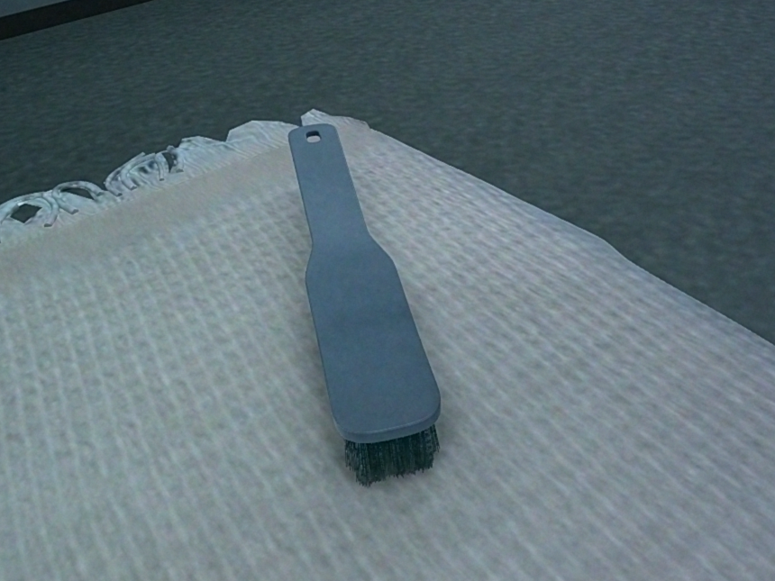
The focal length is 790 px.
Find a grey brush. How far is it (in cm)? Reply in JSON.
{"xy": [378, 405], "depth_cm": 26.7}
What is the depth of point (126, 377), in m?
0.33
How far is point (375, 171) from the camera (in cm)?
46.3
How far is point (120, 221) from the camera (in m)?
0.44
